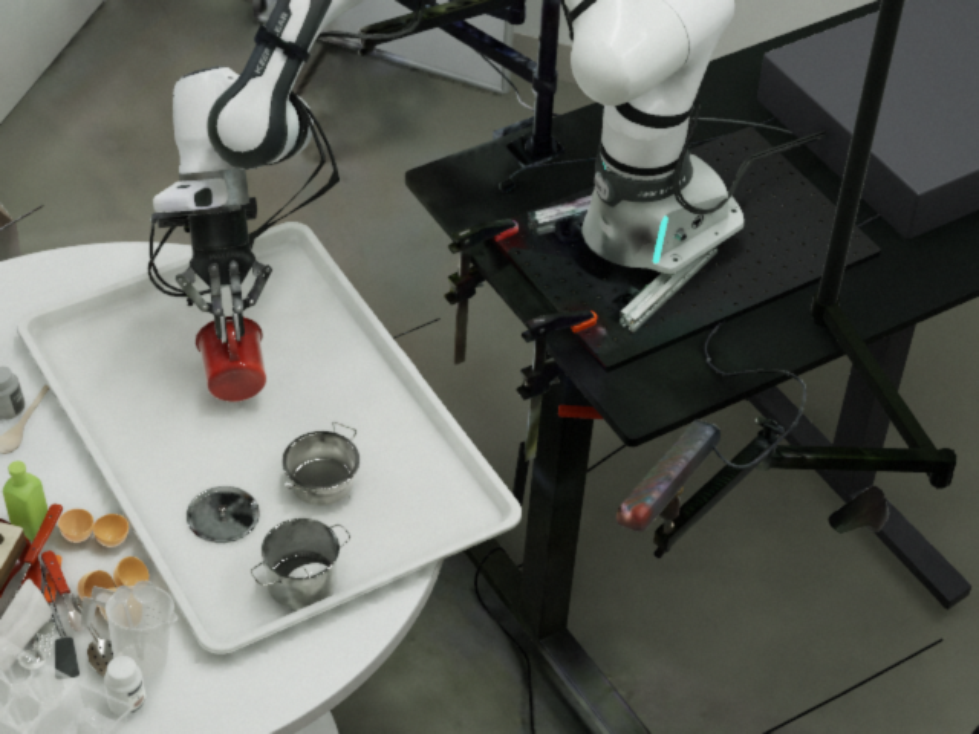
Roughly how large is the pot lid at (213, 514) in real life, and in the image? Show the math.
True span ≈ 9.4 cm
Edges: (186, 514), (259, 514)
Span in pixels = 259 − 186 = 73 px
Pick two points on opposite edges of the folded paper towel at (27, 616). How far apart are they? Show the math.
True span ≈ 4.6 cm
Edges: (11, 605), (42, 626)
Span in pixels = √((42 − 11)² + (626 − 605)²) = 37 px
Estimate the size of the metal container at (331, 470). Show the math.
True span ≈ 9.7 cm
Edges: (284, 469), (359, 460)
Span in pixels = √((359 − 284)² + (469 − 460)²) = 76 px
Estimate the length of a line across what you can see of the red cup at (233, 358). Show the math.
True span ≈ 8.1 cm
Edges: (202, 361), (263, 356)
Span in pixels = √((263 − 202)² + (361 − 356)²) = 61 px
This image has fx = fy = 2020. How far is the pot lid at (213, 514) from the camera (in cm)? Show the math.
Distance from the camera = focal length × true span / span in pixels = 2020 × 9.4 / 73 = 260.1 cm
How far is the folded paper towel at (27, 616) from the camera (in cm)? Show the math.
Distance from the camera = focal length × true span / span in pixels = 2020 × 4.6 / 37 = 251.1 cm
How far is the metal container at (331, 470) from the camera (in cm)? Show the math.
Distance from the camera = focal length × true span / span in pixels = 2020 × 9.7 / 76 = 257.8 cm
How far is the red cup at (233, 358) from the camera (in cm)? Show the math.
Distance from the camera = focal length × true span / span in pixels = 2020 × 8.1 / 61 = 268.2 cm
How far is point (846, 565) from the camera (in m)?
3.53
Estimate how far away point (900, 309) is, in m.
2.76
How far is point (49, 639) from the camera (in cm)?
247.0
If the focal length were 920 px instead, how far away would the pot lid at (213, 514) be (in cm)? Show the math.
Distance from the camera = focal length × true span / span in pixels = 920 × 9.4 / 73 = 118.5 cm
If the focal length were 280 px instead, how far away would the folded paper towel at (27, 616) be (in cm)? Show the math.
Distance from the camera = focal length × true span / span in pixels = 280 × 4.6 / 37 = 34.8 cm
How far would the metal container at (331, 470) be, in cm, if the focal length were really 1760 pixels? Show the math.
Distance from the camera = focal length × true span / span in pixels = 1760 × 9.7 / 76 = 224.6 cm
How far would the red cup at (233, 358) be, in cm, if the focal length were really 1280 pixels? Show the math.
Distance from the camera = focal length × true span / span in pixels = 1280 × 8.1 / 61 = 170.0 cm
